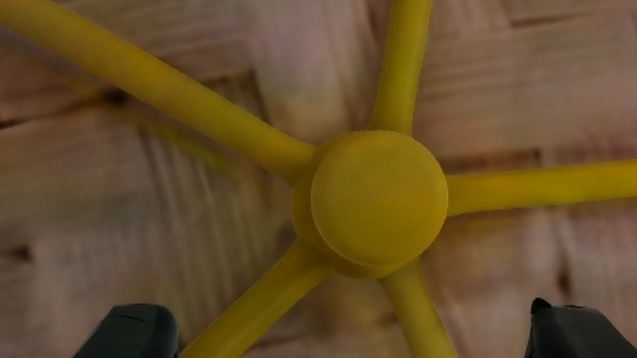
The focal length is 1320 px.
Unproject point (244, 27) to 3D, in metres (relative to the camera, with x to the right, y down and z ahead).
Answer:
(-0.008, -0.017, 0.145)

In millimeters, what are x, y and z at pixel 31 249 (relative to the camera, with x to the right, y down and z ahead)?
(-32, 8, 145)

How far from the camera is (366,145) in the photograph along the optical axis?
5.05 inches

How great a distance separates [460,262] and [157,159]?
0.035 meters

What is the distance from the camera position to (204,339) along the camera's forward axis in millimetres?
141

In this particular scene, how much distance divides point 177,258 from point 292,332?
15 millimetres

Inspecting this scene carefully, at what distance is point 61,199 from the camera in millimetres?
145

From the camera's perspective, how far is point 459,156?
5.72 inches

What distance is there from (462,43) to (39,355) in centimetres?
5.8

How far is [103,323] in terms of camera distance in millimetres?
108

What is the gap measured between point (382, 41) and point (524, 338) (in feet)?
0.119

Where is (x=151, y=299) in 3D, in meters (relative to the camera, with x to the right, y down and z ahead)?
(-0.018, 0.013, 0.144)

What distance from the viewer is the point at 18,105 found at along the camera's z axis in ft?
0.480

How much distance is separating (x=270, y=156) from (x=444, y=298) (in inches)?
0.98

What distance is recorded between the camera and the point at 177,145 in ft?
0.474

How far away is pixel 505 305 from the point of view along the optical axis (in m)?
0.146

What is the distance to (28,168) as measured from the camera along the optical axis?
0.145 meters
